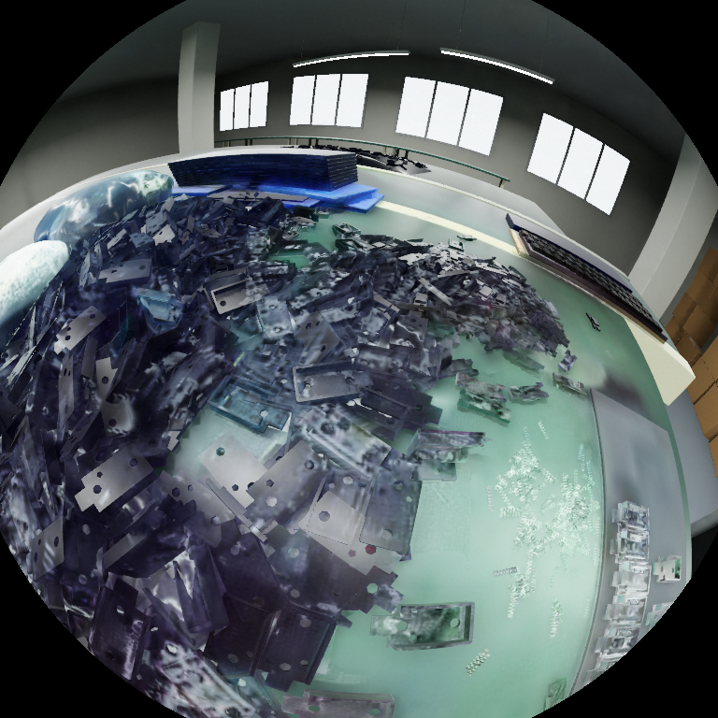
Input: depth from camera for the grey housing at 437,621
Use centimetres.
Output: It's roughly 6.5 cm from the lens.
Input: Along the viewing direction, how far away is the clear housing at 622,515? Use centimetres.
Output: Looks like 8.4 cm.
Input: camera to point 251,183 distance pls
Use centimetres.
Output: Approximately 35.3 cm.
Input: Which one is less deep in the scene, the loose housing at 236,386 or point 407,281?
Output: Closer: the loose housing at 236,386
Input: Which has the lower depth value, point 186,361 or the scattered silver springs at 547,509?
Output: The scattered silver springs at 547,509, by the look of it.
